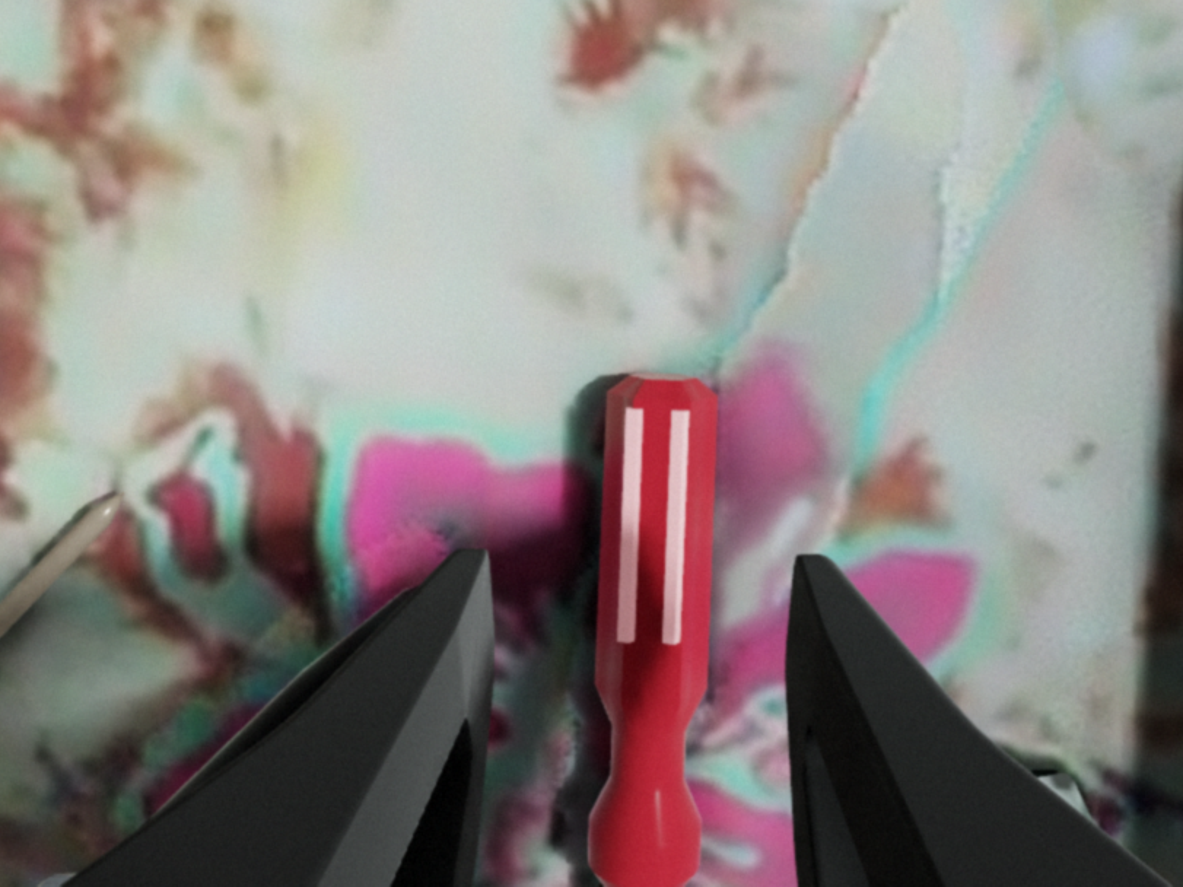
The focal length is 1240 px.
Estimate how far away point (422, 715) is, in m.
0.08
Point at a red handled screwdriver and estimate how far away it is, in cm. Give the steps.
Pixel: (646, 556)
Edges: (596, 628), (708, 632)
Span in the image = √((708 - 596)² + (632 - 628)²) = 112 px
True span ≈ 1.3 cm
Depth = focal length · true span / span in the image = 1240 · 1.3 / 112 = 14.4 cm
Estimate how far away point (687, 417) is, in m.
0.14
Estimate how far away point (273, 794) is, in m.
0.07
